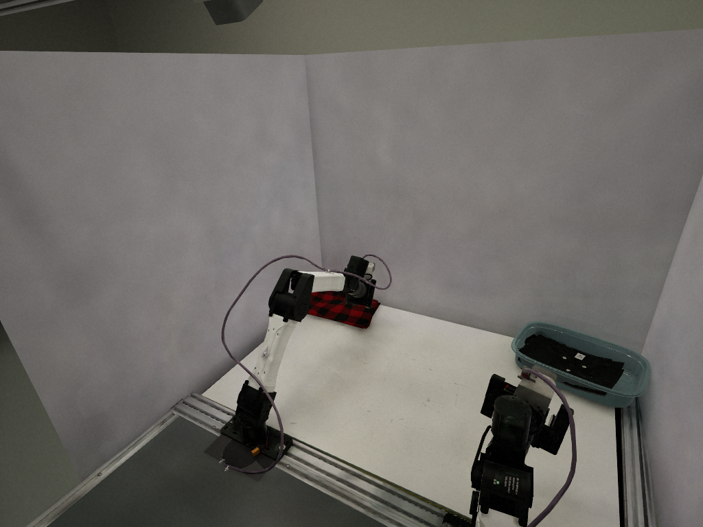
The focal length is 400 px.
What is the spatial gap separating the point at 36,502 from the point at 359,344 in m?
1.639

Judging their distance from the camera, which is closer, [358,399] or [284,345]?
[284,345]

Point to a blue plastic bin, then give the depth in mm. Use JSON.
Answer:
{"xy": [638, 363], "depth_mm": 1177}

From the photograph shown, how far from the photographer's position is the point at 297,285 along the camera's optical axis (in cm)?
105.9

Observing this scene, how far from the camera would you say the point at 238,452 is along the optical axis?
3.395 ft

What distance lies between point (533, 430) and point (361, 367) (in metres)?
0.675

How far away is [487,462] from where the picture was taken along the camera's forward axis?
618mm

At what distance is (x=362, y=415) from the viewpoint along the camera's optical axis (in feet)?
3.708

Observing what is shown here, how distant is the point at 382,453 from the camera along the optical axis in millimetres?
1016

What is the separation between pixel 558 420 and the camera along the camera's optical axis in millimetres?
715

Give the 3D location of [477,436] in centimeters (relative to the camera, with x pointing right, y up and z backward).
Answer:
(32.9, -45.3, -104.7)

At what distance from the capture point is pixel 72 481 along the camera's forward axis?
72.43 inches

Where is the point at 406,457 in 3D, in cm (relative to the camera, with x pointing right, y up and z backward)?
(13.7, -48.6, -100.4)

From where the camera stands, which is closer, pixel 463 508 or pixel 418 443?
pixel 463 508

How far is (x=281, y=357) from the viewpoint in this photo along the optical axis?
1.065 metres

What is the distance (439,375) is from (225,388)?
0.673 m

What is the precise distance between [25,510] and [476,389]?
6.481ft

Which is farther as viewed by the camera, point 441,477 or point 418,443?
point 418,443
